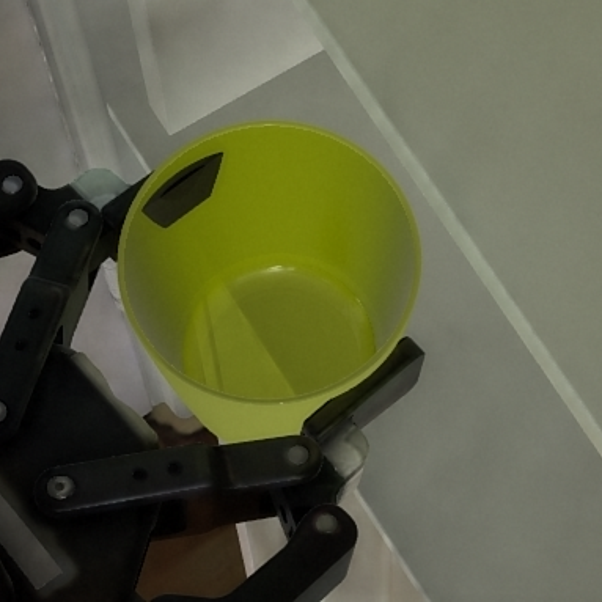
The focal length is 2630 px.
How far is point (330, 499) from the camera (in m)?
0.65
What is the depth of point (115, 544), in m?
0.63
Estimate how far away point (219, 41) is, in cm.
74.1
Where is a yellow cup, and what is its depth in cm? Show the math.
Location: (282, 209)
Endpoints: (154, 363), (384, 168)
Apparent size = √((384 − 154)² + (363 − 168)²) = 302 px
Real size ≈ 7.7 cm
Distance = focal length × real size ÷ apparent size = 2630 × 7.7 ÷ 302 = 67.1 cm
